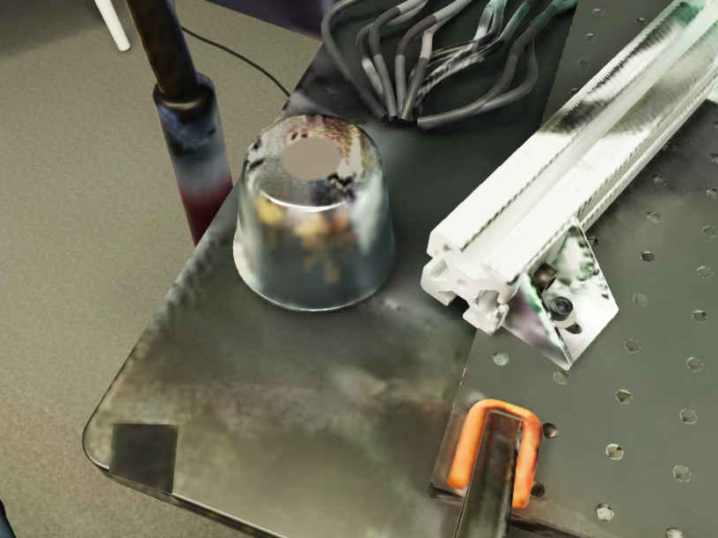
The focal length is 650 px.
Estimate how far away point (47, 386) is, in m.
1.148
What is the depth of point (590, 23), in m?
0.384
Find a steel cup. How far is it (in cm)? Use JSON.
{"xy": [316, 216], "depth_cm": 25.7}
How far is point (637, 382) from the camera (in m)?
0.267
